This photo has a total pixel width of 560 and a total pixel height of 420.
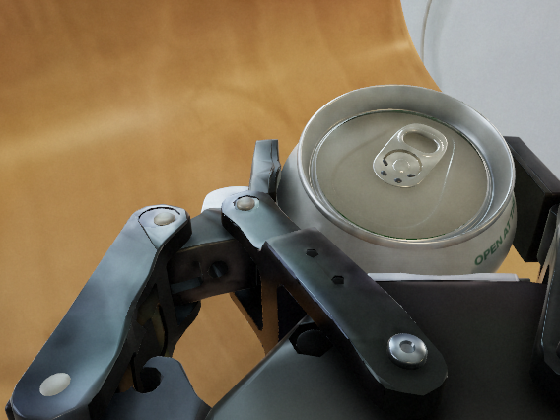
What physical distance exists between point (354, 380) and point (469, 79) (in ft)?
2.481

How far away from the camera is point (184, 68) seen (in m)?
0.284

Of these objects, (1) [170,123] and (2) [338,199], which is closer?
(2) [338,199]

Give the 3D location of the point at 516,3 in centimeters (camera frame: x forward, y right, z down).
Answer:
(63.6, 28.7, -25.1)

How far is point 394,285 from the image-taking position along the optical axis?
0.098m

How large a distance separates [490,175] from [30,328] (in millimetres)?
202

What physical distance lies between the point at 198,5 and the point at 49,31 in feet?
0.249

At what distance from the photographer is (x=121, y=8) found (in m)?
0.260

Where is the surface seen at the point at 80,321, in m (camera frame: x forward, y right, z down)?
(0.087, -0.034, 0.019)

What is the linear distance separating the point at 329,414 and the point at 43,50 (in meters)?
0.245

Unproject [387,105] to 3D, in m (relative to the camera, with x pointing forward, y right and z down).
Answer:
(0.151, 0.031, -0.030)

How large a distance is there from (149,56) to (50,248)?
11.2cm

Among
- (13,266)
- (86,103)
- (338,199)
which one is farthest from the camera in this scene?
(86,103)

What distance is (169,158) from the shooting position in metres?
0.280

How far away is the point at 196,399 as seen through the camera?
8.1 centimetres

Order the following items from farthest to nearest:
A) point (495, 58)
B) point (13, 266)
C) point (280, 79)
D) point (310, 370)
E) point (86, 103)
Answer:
point (495, 58)
point (280, 79)
point (86, 103)
point (13, 266)
point (310, 370)

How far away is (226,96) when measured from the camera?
0.957 ft

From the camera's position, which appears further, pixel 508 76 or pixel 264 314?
pixel 508 76

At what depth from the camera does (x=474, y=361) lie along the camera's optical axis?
0.082 metres

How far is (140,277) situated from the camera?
98 millimetres

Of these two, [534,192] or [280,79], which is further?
[280,79]

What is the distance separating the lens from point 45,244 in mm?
253

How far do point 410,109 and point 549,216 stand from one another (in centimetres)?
4.8
